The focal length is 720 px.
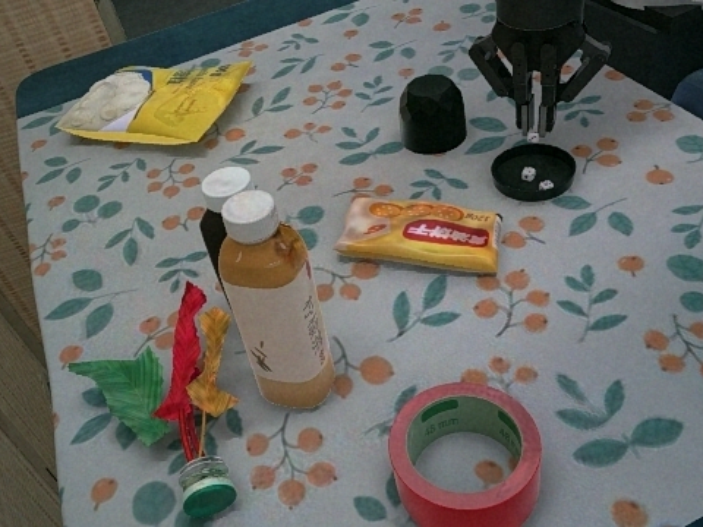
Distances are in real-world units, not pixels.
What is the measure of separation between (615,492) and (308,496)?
214 millimetres

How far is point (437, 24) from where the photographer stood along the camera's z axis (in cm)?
105.6

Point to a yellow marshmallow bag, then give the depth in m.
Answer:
(151, 90), 0.957 m

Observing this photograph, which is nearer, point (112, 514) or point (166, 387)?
point (112, 514)

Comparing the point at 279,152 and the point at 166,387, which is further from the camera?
the point at 279,152

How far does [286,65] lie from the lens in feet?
3.429

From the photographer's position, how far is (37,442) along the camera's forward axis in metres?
1.240

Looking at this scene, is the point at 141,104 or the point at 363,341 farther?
the point at 141,104

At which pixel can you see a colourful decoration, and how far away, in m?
[123,394], 0.579 m

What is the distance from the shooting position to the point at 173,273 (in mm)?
738

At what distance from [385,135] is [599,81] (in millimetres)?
262

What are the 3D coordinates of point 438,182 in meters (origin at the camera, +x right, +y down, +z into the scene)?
(0.094, -0.088, 0.781)

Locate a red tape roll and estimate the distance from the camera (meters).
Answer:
(421, 422), 0.522 meters

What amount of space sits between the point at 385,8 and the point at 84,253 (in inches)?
24.67

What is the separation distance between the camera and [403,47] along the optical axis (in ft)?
3.352

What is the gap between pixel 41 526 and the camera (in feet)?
3.253

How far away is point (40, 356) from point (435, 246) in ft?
4.290

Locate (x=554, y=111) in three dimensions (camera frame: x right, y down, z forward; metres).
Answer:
(0.197, -0.148, 0.711)

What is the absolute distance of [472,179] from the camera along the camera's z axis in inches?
30.53

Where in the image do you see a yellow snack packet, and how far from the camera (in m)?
(441, 246), 0.670 m

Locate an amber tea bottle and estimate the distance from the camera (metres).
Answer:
(290, 302), 0.504 metres

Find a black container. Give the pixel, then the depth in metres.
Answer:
[437, 125], 0.795 metres

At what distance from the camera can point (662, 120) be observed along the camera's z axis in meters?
0.794
